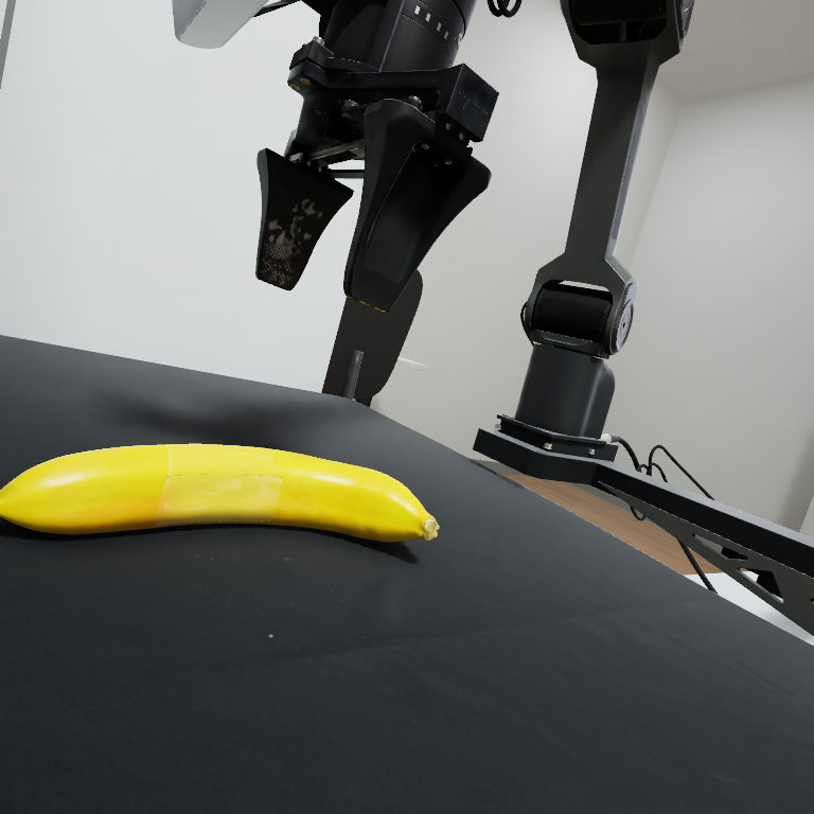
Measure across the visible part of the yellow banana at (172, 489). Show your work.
Actual size ≈ 17.0 cm
Edges: (5, 485), (415, 496)
Size in the image = √((415 - 5)² + (496 - 485)²) = 410 px
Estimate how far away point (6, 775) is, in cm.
11.7
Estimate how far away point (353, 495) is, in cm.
28.3
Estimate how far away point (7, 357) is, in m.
0.480
